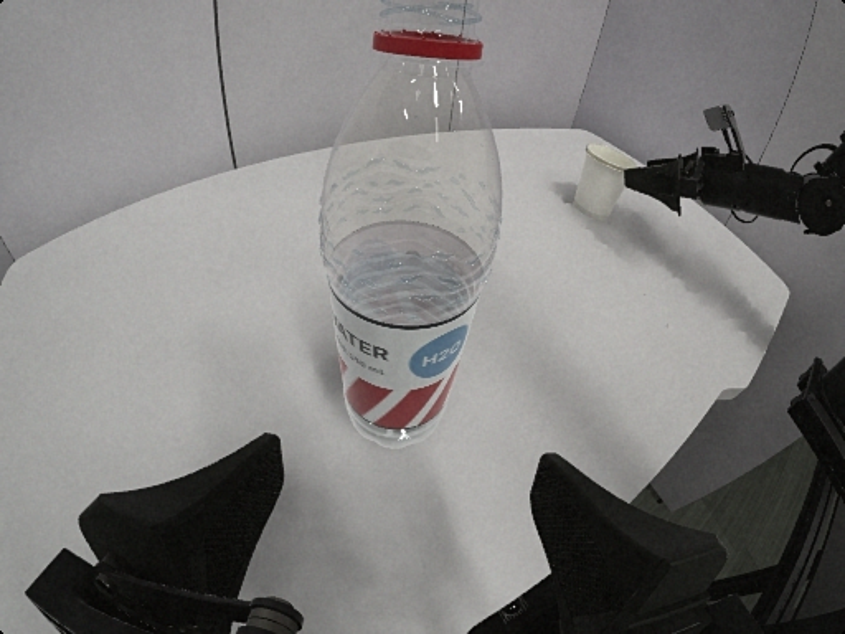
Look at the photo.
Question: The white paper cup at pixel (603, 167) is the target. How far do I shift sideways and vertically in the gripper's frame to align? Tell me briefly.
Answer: Shift 0.228 m right and 0.168 m up.

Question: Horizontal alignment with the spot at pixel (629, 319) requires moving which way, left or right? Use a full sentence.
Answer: The spot at pixel (629, 319) is positioned to the gripper's right.

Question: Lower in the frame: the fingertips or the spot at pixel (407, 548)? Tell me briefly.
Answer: The spot at pixel (407, 548) is lower in the frame.

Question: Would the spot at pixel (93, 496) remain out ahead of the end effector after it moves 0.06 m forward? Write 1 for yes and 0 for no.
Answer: 0

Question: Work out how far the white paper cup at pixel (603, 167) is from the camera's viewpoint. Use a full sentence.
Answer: The camera is separated from the white paper cup by 0.383 m.

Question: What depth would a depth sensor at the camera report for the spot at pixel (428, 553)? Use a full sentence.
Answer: From the lens, the spot at pixel (428, 553) is about 0.178 m away.

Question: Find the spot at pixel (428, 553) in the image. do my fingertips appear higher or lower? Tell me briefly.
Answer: The fingertips are higher in the image.

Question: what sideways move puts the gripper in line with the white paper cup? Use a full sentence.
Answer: I need to move sideways to line up with the white paper cup, and the move is 0.228 m right.

